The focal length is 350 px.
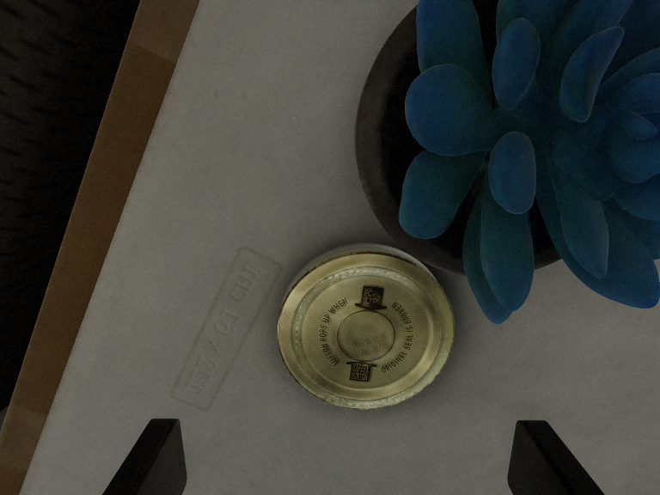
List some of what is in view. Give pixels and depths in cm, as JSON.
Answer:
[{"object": "gold jar lid", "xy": [369, 356], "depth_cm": 13.3}]

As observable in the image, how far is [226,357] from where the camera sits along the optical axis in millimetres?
146

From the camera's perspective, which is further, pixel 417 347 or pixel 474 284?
pixel 417 347

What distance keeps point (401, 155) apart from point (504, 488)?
17.3 cm

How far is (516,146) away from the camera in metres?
0.050

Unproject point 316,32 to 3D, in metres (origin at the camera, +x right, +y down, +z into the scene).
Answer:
(-0.004, -0.068, 0.112)

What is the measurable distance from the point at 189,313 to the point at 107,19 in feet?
0.536

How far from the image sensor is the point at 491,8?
64mm

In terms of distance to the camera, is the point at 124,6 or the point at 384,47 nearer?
the point at 384,47

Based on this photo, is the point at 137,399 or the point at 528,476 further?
the point at 137,399

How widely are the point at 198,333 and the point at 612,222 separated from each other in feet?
0.448

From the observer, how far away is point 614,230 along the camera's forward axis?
0.063 metres

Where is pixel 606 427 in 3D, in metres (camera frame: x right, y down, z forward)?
(0.120, 0.078, 0.154)

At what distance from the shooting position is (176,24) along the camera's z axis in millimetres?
147

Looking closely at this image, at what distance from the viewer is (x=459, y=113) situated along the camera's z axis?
5.2cm

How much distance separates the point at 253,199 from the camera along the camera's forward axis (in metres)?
0.127

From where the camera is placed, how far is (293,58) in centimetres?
11.4

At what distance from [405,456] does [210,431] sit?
0.088 m
